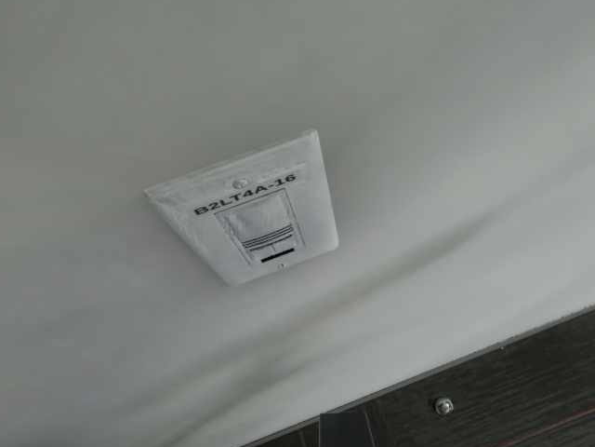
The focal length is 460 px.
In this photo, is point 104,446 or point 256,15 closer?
point 256,15

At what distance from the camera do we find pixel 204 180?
0.191 meters

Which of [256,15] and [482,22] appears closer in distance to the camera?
[256,15]

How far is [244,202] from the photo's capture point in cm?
21.1

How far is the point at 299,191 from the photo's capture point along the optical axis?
0.715 ft

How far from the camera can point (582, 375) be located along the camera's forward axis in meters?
1.136

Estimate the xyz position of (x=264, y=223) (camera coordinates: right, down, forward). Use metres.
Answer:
(-0.016, 0.000, 0.229)

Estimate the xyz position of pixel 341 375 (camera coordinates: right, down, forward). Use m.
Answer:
(0.072, 0.246, 0.736)

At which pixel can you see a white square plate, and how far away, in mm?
(202,204), 201 mm

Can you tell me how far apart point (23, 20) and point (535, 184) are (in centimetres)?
31.7

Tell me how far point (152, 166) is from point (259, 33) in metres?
0.068

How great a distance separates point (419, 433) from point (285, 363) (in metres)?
0.775

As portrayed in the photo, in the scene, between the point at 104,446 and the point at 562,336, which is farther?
the point at 562,336

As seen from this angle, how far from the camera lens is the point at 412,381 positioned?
1.155 meters

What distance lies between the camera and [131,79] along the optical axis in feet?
0.473

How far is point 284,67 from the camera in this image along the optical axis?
159mm

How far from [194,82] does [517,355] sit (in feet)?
4.141

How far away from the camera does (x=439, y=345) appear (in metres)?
0.815
